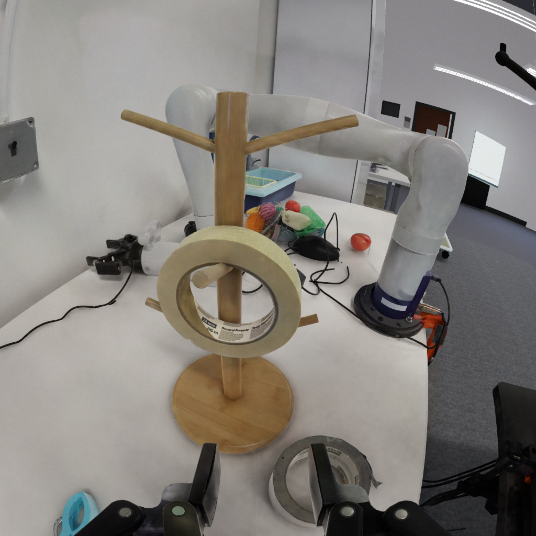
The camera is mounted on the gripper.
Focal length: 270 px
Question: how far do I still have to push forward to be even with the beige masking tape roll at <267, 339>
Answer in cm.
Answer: 11.0 cm.

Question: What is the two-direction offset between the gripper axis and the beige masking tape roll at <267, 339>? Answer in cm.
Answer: Right by 0.1 cm, up by 2.1 cm.

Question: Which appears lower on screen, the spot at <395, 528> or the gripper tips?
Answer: The spot at <395, 528>.

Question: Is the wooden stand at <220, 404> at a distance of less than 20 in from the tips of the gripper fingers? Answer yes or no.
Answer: Yes.

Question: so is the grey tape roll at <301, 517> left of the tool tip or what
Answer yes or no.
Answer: No.

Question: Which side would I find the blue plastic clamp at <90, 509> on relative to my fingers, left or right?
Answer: Left.

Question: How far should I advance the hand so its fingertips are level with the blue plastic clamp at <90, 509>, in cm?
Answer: 2.9 cm.

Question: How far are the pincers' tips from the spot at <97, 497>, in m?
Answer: 0.266 m.

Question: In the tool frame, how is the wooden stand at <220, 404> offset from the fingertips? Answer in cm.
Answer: Left by 5.9 cm, down by 10.3 cm, forward by 19.3 cm.

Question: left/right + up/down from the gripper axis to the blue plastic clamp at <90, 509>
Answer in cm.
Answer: Left by 18.4 cm, down by 16.4 cm.

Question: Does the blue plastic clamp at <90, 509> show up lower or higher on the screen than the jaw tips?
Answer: Lower.

